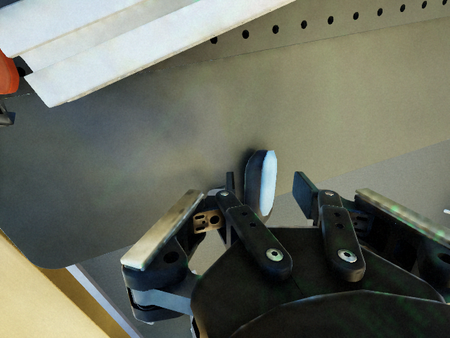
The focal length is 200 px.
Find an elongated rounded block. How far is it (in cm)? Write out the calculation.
Pixel: (256, 171)
Edges: (244, 186), (275, 187)
Size in the image = sqrt((275 - 244)^2 + (187 - 186)^2) = 31 px
Physical size: about 3.0 cm
Distance from the camera = focal length * physical size / size in the image = 200 * 3.0 / 31 = 19.4 cm
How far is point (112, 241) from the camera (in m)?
0.205
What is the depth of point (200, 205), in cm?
11.4
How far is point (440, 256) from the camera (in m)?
0.077
